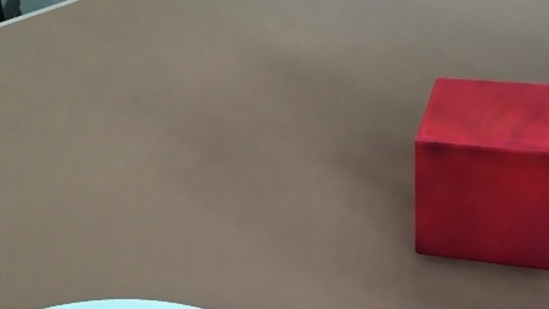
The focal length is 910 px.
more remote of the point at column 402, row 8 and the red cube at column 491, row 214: The point at column 402, row 8.
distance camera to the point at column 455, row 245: 13.1 in.
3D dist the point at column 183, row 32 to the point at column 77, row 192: 6.6 in.
